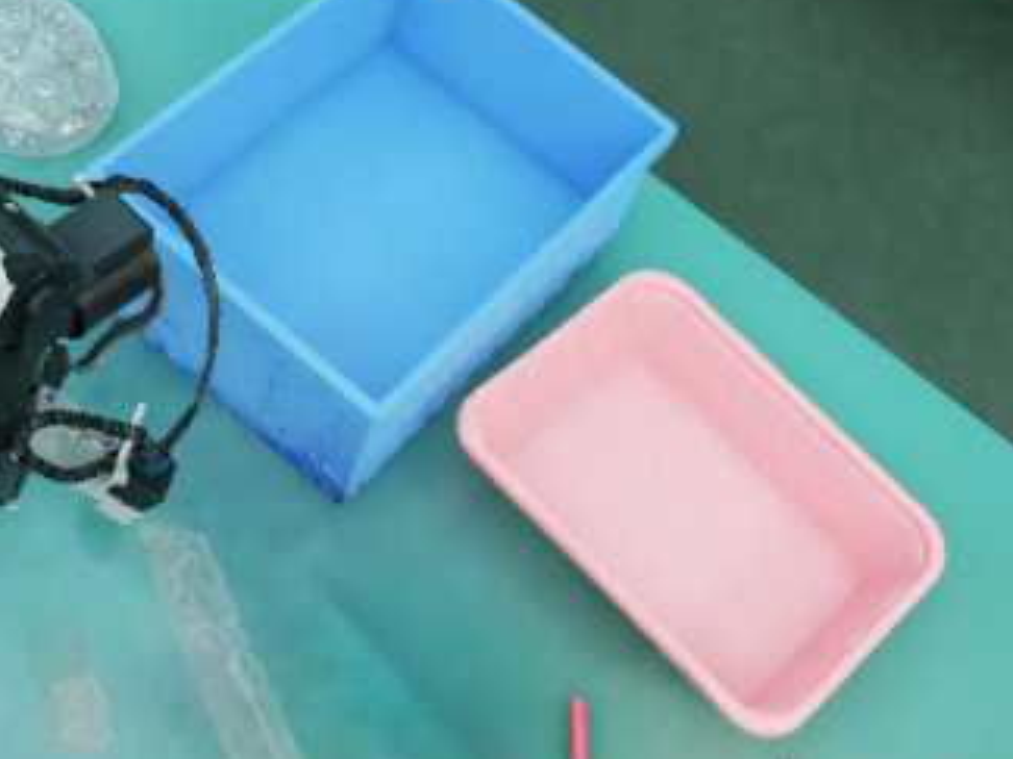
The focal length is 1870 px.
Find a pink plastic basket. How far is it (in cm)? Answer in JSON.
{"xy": [773, 557], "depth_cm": 128.5}
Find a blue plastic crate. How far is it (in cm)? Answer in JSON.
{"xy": [420, 123], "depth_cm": 142.4}
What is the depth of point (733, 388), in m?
1.31
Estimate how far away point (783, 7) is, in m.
2.60
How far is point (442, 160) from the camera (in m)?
1.41
